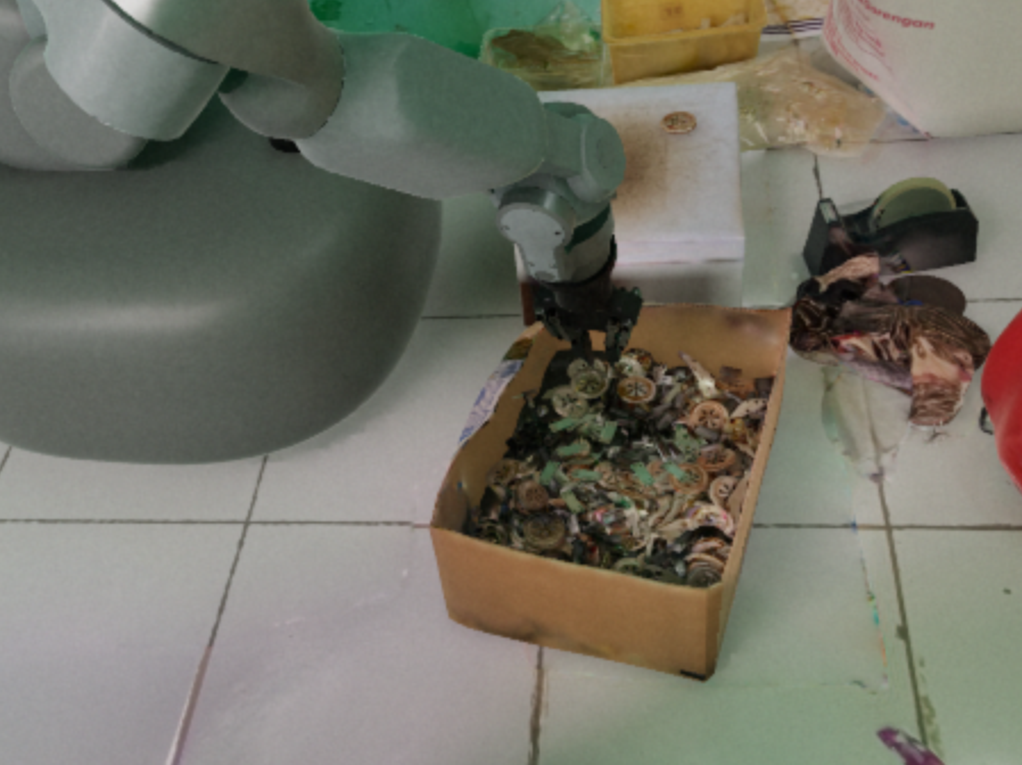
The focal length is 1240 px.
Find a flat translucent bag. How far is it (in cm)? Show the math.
Pixel: (879, 417)
Edge pixels: (822, 405), (901, 437)
Size in pixels = √((901 - 822)² + (437 - 405)²) = 85 px
True size ≈ 7.9 cm
Distance = focal length × true size / size in pixels = 1240 × 7.9 / 85 = 115.2 cm
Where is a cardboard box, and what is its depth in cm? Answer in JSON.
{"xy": [556, 615], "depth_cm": 104.3}
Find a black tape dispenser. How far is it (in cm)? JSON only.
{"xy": [900, 242], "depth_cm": 131.2}
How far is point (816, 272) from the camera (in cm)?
135.0
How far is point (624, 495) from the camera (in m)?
1.152
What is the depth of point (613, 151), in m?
0.896
